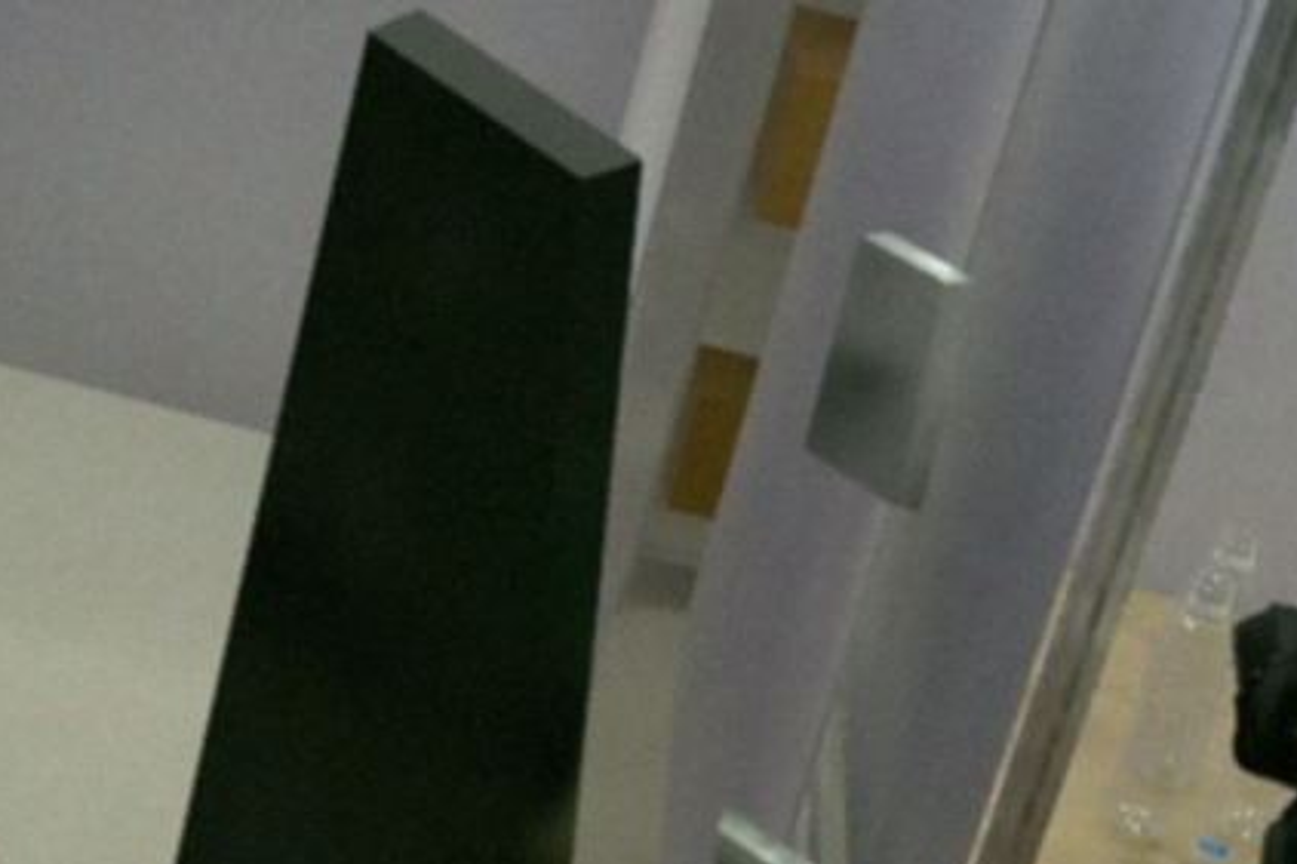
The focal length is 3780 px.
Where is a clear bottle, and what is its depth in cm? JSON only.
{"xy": [1175, 730], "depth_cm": 281.3}
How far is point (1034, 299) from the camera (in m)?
2.61
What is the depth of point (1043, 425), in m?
2.42
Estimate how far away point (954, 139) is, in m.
2.04
